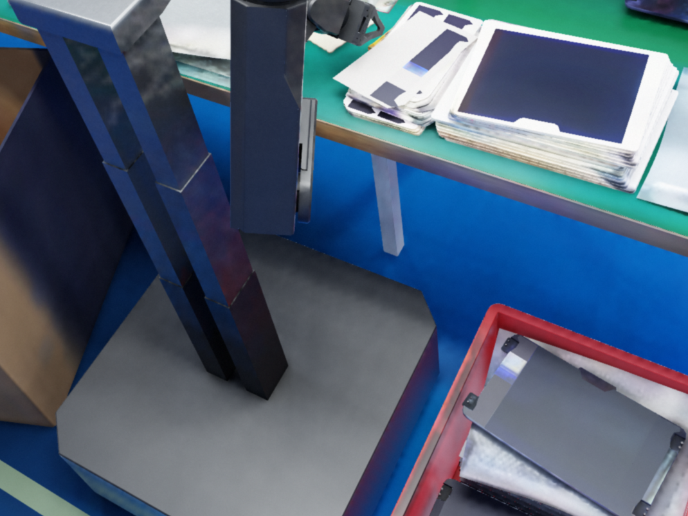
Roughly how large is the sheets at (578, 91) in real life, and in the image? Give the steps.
Real span ≈ 28.8 cm
Endpoints: (469, 62), (660, 114)
Span in pixels = √((660 - 469)² + (114 - 62)²) = 198 px
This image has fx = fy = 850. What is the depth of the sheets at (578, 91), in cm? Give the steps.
Distance from the camera = focal length · real span / span in pixels = 850 · 28.8 / 198 = 123.6 cm
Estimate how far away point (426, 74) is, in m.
1.334
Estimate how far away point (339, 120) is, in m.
1.346
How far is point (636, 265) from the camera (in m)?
2.018
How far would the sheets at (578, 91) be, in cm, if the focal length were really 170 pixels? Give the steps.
Distance from the camera = focal length · real span / span in pixels = 170 · 28.8 / 198 = 24.7 cm
